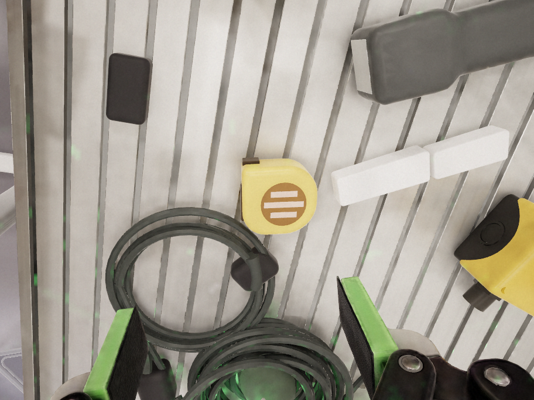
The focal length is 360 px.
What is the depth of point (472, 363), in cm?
9.4
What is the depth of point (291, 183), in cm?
26.8
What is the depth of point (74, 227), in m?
0.321
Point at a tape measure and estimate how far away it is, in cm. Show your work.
Pixel: (283, 200)
Endpoints: (240, 195), (317, 195)
Size in pixels = 317 - 240 = 77 px
Actual size ≈ 5.9 cm
Distance = focal length * actual size / size in pixels = 360 * 5.9 / 77 = 27.6 cm
